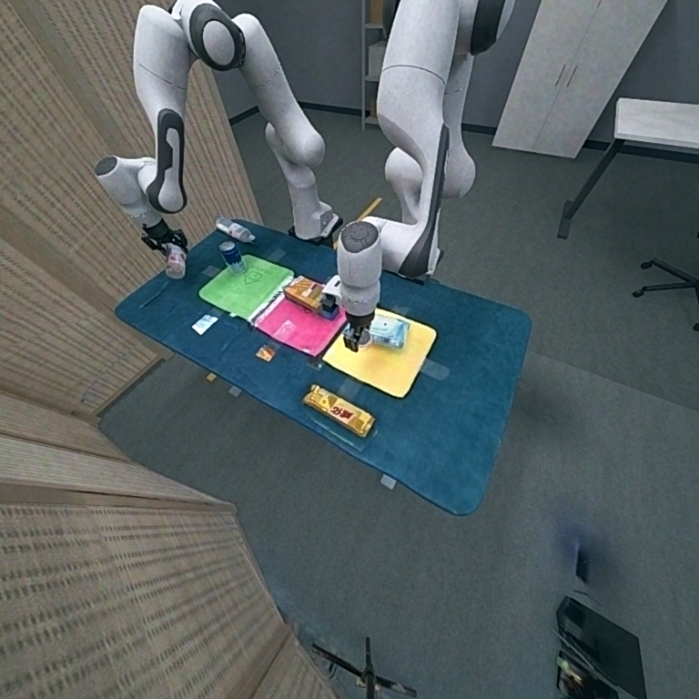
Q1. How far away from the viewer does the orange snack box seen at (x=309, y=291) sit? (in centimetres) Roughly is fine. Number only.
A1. 91

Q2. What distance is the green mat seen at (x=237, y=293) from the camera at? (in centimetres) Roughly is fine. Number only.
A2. 102

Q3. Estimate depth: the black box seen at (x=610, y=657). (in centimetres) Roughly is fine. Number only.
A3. 92

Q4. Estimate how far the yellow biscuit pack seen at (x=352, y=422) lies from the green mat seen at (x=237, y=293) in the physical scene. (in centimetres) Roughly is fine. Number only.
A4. 69

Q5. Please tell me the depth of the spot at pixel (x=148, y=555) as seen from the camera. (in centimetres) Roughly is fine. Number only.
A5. 63

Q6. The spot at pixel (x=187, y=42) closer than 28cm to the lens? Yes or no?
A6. No

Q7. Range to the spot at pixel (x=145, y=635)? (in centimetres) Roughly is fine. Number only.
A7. 50

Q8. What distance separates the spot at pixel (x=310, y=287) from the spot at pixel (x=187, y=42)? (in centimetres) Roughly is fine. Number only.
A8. 65

